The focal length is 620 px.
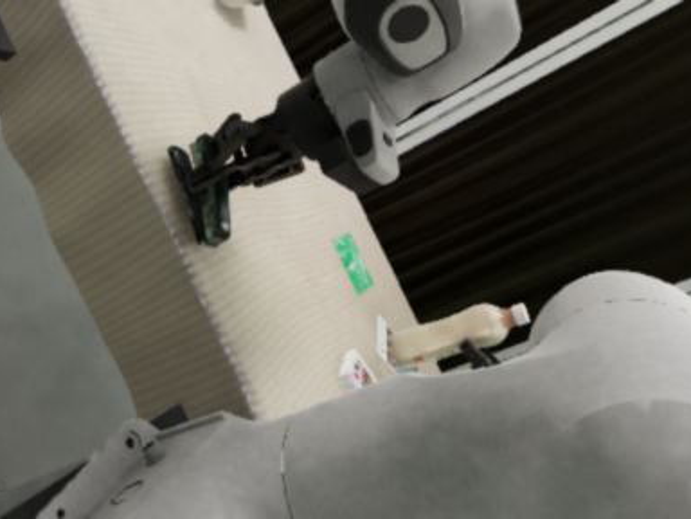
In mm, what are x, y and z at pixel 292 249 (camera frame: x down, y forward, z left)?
(-14, 851, 74)

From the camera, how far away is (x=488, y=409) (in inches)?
11.69

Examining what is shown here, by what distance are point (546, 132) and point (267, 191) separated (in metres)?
0.718

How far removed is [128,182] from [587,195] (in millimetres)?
1057

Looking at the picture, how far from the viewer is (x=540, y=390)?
0.908ft

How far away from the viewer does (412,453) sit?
0.327 m

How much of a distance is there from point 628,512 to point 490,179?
120.6cm

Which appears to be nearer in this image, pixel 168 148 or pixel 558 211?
pixel 168 148

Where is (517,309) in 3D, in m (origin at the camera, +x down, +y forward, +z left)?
(0.074, 0.943, -0.257)

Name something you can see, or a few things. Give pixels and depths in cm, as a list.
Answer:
- green packet (344,249): 100.8 cm
- black stapler (209,227): 62.4 cm
- picture card (385,332): 102.1 cm
- beige bottle (427,348): 98.1 cm

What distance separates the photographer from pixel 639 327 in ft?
0.940

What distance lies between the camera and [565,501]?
24.0 centimetres

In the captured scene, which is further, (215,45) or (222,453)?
(215,45)

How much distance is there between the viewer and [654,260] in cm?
143.8

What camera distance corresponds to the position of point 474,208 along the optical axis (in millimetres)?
1418

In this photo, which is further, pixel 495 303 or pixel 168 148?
pixel 495 303

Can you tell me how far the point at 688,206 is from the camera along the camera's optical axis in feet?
4.476

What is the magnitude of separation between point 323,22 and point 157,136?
31.87 inches
